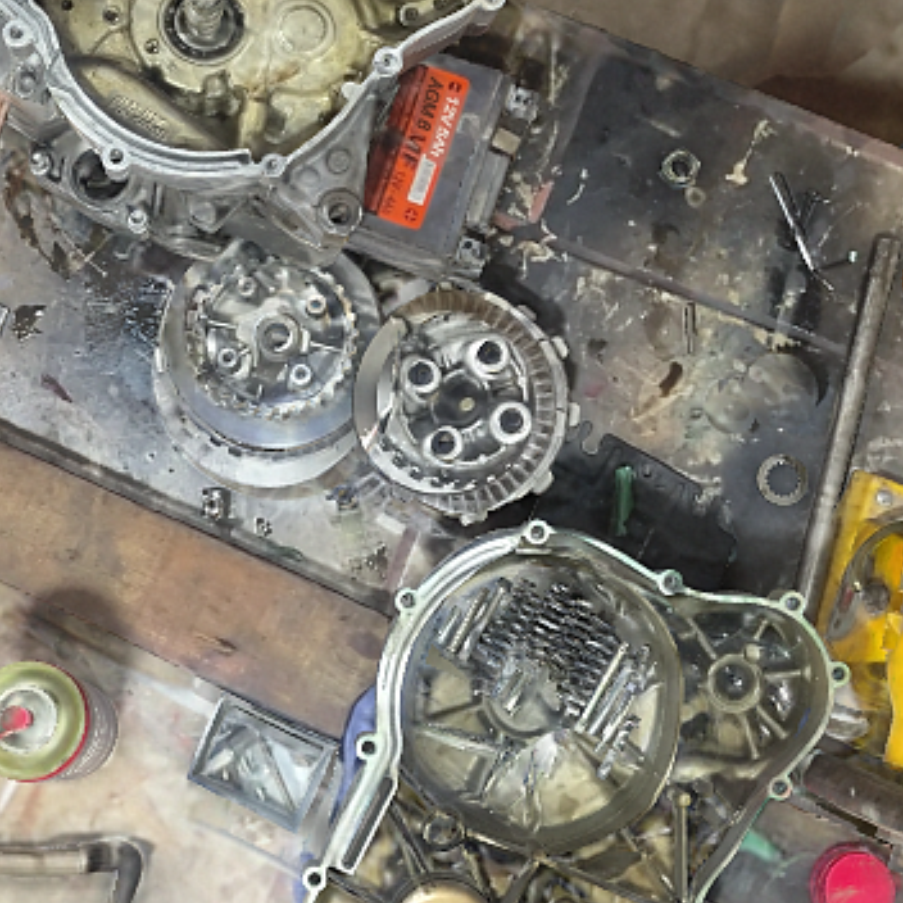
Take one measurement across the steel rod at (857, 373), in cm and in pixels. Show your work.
Real span ~ 18.1 cm
Edge pixels: (810, 561), (892, 240)
Span in the image = sqrt((892 - 810)**2 + (561 - 240)**2) = 331 px
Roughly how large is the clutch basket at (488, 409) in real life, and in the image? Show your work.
Real span ~ 11.4 cm
Edge pixels: (425, 504), (504, 300)
Span in the image = sqrt((504 - 425)**2 + (504 - 300)**2) = 219 px
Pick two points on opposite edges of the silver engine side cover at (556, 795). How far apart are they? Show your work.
Real span ~ 18.5 cm
Edge pixels: (362, 731), (733, 854)
Span in the image = sqrt((733 - 362)**2 + (854 - 731)**2) = 391 px
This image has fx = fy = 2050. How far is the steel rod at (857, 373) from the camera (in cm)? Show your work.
Distance = focal length * real span / span in the image = 2050 * 18.1 / 331 = 112.1 cm
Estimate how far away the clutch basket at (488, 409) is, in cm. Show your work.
Distance = focal length * real span / span in the image = 2050 * 11.4 / 219 = 106.7 cm
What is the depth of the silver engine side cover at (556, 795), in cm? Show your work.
Distance = focal length * real span / span in the image = 2050 * 18.5 / 391 = 97.0 cm
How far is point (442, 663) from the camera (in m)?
1.001
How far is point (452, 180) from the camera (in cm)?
104.7
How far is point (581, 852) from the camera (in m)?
0.971
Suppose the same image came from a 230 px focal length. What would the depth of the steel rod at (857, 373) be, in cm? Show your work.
Distance = focal length * real span / span in the image = 230 * 18.1 / 331 = 12.6 cm
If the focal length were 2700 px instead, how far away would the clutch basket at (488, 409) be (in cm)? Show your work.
Distance = focal length * real span / span in the image = 2700 * 11.4 / 219 = 140.5 cm
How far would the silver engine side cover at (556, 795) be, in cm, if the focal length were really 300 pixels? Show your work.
Distance = focal length * real span / span in the image = 300 * 18.5 / 391 = 14.2 cm
